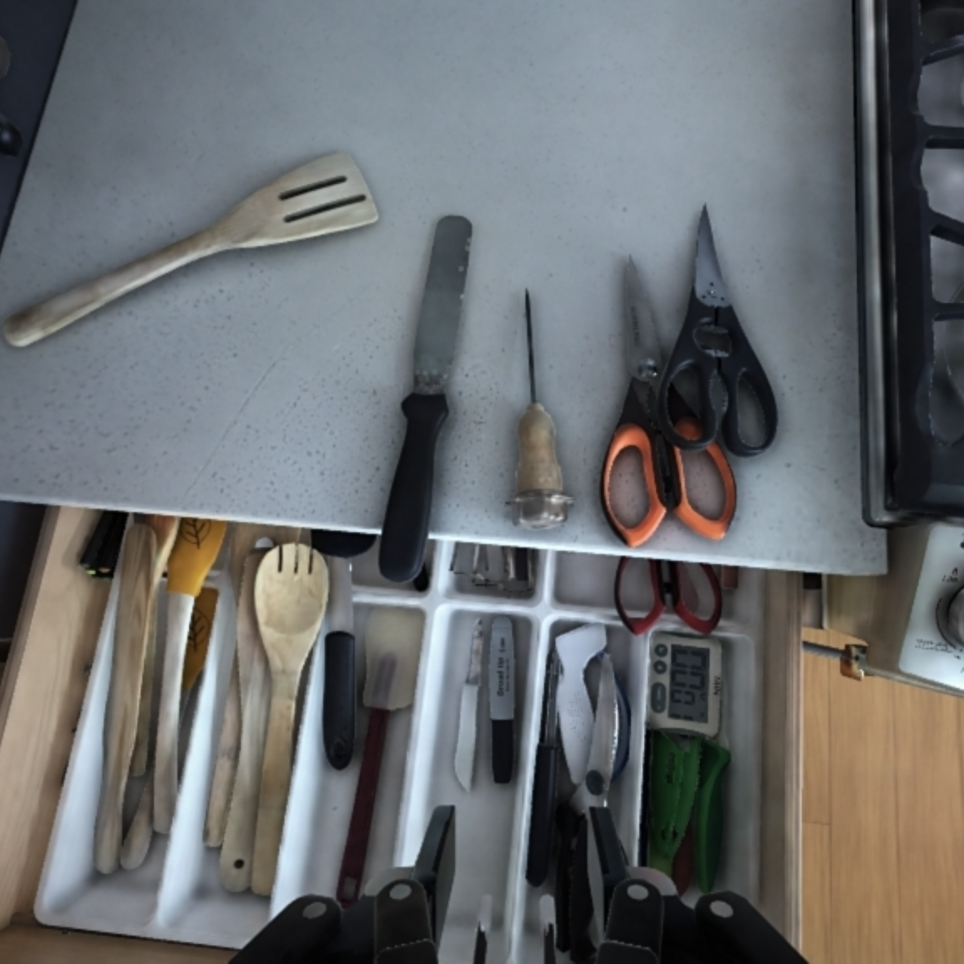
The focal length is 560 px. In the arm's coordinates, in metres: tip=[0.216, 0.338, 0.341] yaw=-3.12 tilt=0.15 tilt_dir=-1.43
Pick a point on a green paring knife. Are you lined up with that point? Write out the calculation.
Green paring knife: at (707, 785)
Going straight down, the gripper lands at: (535, 683)
Offset right in the image ≈ 0.147 m
Offset up in the image ≈ -0.087 m
Image right, in the arm's axes = (cos(yaw), sin(yaw)) = (cos(-3.12), sin(-3.12)) = (-1.000, -0.022)
Image up, in the arm's axes = (-sin(yaw), cos(yaw)) = (0.022, -1.000)
Move = offset right * image right + offset up * image up = 0.147 * (-1.000, -0.022) + (-0.087) * (0.022, -1.000) = (-0.149, 0.084) m
New position = tip + move = (0.216, 0.338) + (-0.149, 0.084) = (0.067, 0.422) m
Length of the move = sqrt((-0.149)^2 + 0.084^2) = 0.171 m
Lined up (within 0.02 m)? 0.171 >= 0.02, so no
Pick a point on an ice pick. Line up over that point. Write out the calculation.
Ice pick: at (538, 435)
Going straight down, the gripper lands at: (535, 683)
Offset right in the image ≈ 0.003 m
Offset up in the image ≈ 0.177 m
Image right, in the arm's axes = (cos(yaw), sin(yaw)) = (cos(-3.12), sin(-3.12)) = (-1.000, -0.022)
Image up, in the arm's axes = (-sin(yaw), cos(yaw)) = (0.022, -1.000)
Move = offset right * image right + offset up * image up = 0.003 * (-1.000, -0.022) + 0.177 * (0.022, -1.000) = (0.001, -0.177) m
New position = tip + move = (0.216, 0.338) + (0.001, -0.177) = (0.217, 0.161) m
Length of the move = sqrt(0.001^2 + (-0.177)^2) = 0.177 m
Already lined up (within 0.02 m)? 0.177 >= 0.02, so no
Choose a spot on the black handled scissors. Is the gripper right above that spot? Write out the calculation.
Black handled scissors: at (708, 293)
Going straight down, the gripper lands at: (535, 683)
Offset right in the image ≈ 0.125 m
Offset up in the image ≈ 0.287 m
Image right, in the arm's axes = (cos(yaw), sin(yaw)) = (cos(-3.12), sin(-3.12)) = (-1.000, -0.022)
Image up, in the arm's axes = (-sin(yaw), cos(yaw)) = (0.022, -1.000)
Move = offset right * image right + offset up * image up = 0.125 * (-1.000, -0.022) + 0.287 * (0.022, -1.000) = (-0.119, -0.290) m
New position = tip + move = (0.216, 0.338) + (-0.119, -0.290) = (0.097, 0.048) m
Length of the move = sqrt((-0.119)^2 + (-0.290)^2) = 0.313 m
Lined up (within 0.02 m)? 0.313 >= 0.02, so no
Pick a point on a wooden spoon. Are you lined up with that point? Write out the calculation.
Wooden spoon: at (285, 605)
Going straight down, the gripper lands at: (535, 683)
Offset right in the image ≈ -0.213 m
Offset up in the image ≈ 0.064 m
Image right, in the arm's axes = (cos(yaw), sin(yaw)) = (cos(-3.12), sin(-3.12)) = (-1.000, -0.022)
Image up, in the arm's axes = (-sin(yaw), cos(yaw)) = (0.022, -1.000)
Move = offset right * image right + offset up * image up = -0.213 * (-1.000, -0.022) + 0.064 * (0.022, -1.000) = (0.214, -0.059) m
New position = tip + move = (0.216, 0.338) + (0.214, -0.059) = (0.430, 0.279) m
Length of the move = sqrt(0.214^2 + (-0.059)^2) = 0.222 m
Lined up (within 0.02 m)? 0.222 >= 0.02, so no
